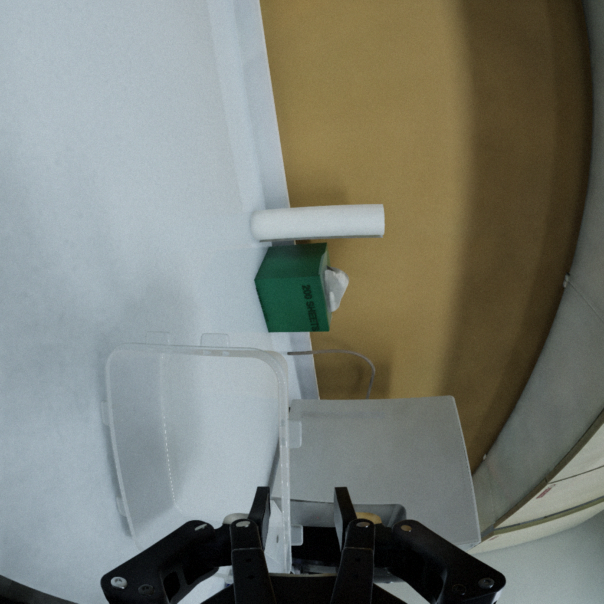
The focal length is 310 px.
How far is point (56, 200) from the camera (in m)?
0.137
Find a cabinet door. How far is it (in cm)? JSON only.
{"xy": [594, 479], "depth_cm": 50.3}
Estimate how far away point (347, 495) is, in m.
0.139
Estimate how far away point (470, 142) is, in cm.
44.2
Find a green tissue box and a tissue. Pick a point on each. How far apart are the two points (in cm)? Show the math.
Green tissue box: at (281, 286), depth ≈ 49.6 cm
Tissue: at (340, 286), depth ≈ 51.0 cm
Gap in the image plane ≈ 9.8 cm
Depth gap = 51.0 - 49.6 = 1.4 cm
Total distance = √(gap in the image plane² + depth gap²) = √(9.8² + 1.4²) = 9.9 cm
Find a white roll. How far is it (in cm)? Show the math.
Position in the image: (355, 219)
Edges: (250, 225), (384, 220)
Size in pixels = √((384 - 250)² + (225 - 220)²) = 134 px
Physical size ≈ 21.2 cm
Depth = focal length · physical size / size in pixels = 310 · 21.2 / 134 = 49.0 cm
